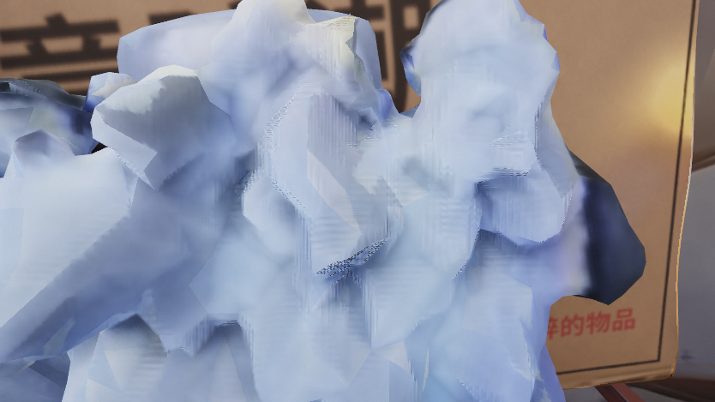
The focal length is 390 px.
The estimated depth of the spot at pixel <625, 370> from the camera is 329 millimeters.
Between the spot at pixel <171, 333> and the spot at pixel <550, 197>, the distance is 71 millimeters.
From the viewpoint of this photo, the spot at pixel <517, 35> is 79 millimeters away.
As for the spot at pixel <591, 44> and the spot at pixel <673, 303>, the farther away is the spot at pixel <673, 303>.
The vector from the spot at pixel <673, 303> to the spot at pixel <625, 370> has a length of 73 millimeters.
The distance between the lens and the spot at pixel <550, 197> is 65 millimeters.
